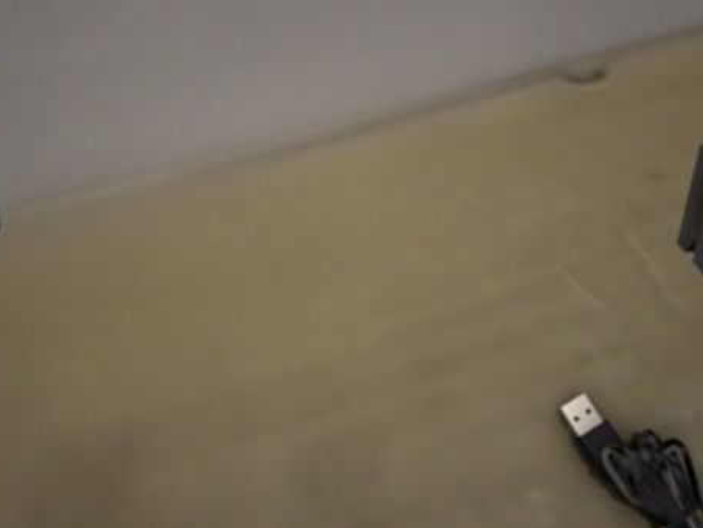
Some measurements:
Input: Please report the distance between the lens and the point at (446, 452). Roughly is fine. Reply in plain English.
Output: I'd say 0.28 m.
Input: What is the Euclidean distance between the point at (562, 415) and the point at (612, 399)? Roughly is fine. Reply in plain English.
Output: Straight line: 0.02 m.
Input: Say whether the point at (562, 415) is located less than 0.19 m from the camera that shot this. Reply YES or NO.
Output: NO
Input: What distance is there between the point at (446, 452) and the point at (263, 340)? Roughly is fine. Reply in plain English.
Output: About 0.09 m apart.
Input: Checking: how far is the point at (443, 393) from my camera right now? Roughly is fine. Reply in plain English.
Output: About 0.29 m.
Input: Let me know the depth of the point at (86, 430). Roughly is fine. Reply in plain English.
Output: I'd estimate 0.28 m.
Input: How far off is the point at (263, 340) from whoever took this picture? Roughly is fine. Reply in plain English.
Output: It's 0.29 m away.
